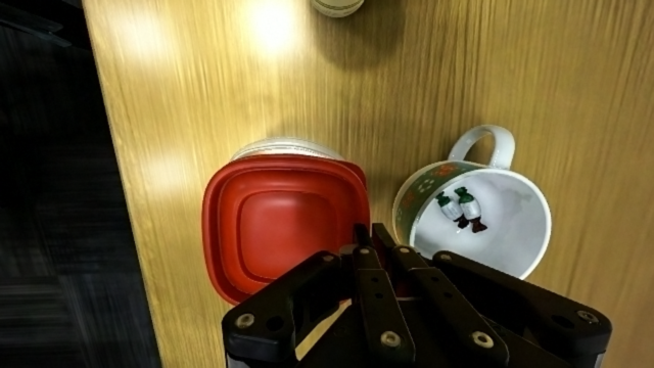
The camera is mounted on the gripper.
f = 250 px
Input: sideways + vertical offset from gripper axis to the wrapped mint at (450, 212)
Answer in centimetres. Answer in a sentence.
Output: In the end effector's frame, pointing the fingers straight at the wrapped mint at (450, 212) calls for a shift of 11.2cm to the right and 2.0cm down.
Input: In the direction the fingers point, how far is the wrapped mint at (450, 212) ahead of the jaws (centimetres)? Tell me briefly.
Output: 10.0cm more.
